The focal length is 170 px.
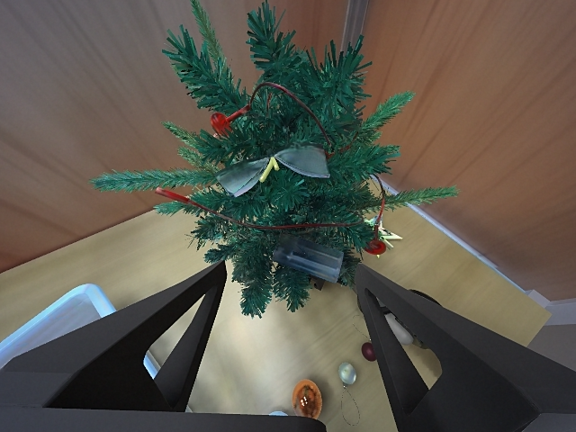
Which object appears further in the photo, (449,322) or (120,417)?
(449,322)

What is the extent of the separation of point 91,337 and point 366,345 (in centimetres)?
38.2

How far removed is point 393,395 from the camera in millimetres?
74

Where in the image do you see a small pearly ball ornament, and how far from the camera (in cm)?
(347,374), 28.3 cm

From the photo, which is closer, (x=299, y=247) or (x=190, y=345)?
(x=190, y=345)

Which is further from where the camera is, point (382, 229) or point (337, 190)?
point (382, 229)

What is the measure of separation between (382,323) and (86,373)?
0.353ft

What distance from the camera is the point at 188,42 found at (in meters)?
0.119

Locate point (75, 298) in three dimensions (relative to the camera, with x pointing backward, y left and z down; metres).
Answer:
(-0.297, 0.364, 0.141)

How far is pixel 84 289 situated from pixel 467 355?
0.482 meters

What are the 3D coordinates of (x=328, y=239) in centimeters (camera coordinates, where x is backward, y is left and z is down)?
(-21.3, -4.9, 2.9)

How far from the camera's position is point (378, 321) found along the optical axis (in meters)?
0.090

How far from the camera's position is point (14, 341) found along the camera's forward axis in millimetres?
259

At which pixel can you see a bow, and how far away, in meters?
(229, 178), 0.136 meters

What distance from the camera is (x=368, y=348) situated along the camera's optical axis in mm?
303

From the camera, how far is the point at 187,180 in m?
0.154

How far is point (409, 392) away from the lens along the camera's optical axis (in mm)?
72

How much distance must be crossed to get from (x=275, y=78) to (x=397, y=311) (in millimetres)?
162

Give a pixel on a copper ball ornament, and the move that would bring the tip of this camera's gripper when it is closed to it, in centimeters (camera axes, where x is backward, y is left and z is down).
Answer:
(310, 400), offset (-14.2, -3.0, 23.7)

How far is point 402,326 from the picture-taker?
25.7 centimetres
